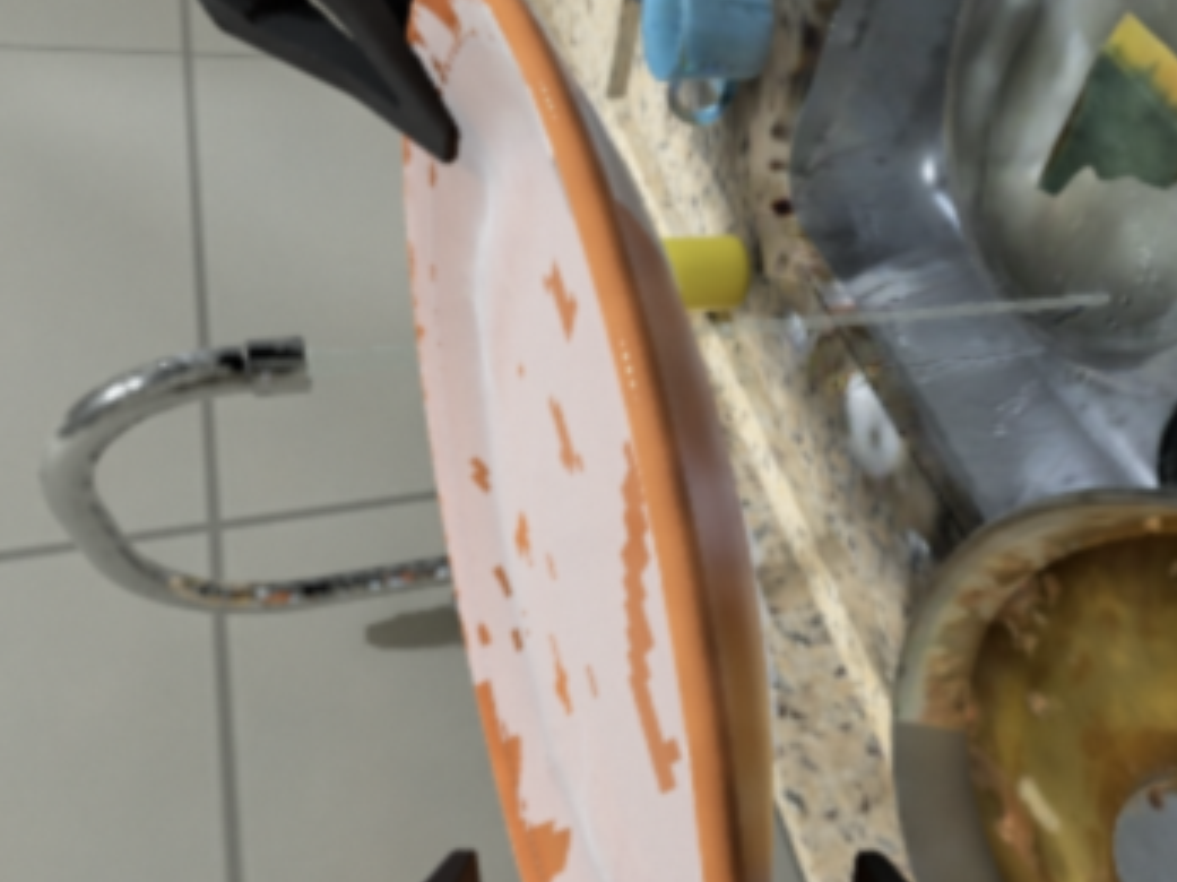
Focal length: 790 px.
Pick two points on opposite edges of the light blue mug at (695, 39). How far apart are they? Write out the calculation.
Real size ≈ 10.0 cm
Edges: (641, 39), (773, 39)
Size in the image = 773 − 641 = 132 px
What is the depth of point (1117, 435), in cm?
52.8
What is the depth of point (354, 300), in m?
0.678
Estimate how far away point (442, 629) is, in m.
0.539
